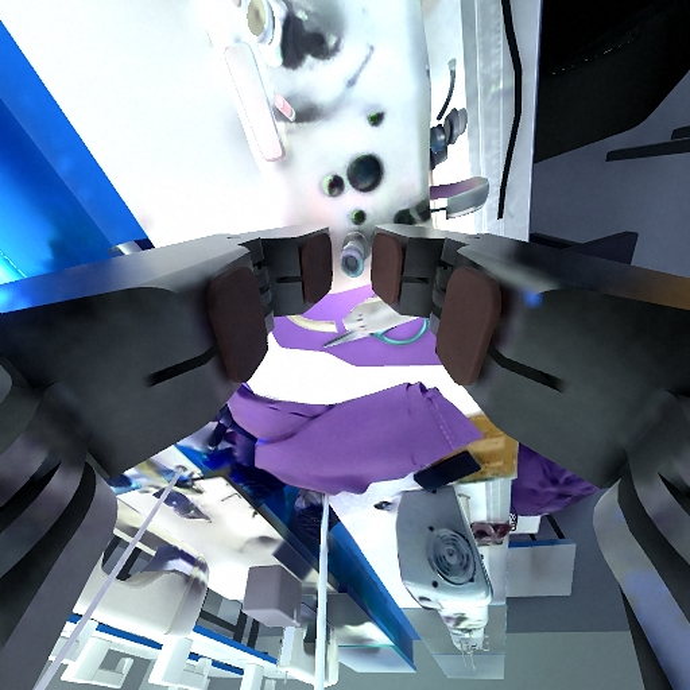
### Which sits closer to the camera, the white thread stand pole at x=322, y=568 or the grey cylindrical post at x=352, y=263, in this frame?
The grey cylindrical post

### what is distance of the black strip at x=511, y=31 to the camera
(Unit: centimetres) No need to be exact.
Approx. 24 centimetres

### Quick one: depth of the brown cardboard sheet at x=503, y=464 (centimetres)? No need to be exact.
Approx. 61 centimetres

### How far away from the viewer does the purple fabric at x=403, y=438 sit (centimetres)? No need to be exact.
Approx. 54 centimetres

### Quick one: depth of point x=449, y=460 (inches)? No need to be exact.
Approx. 23 inches

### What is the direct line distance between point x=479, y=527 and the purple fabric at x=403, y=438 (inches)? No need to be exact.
Approx. 21 inches

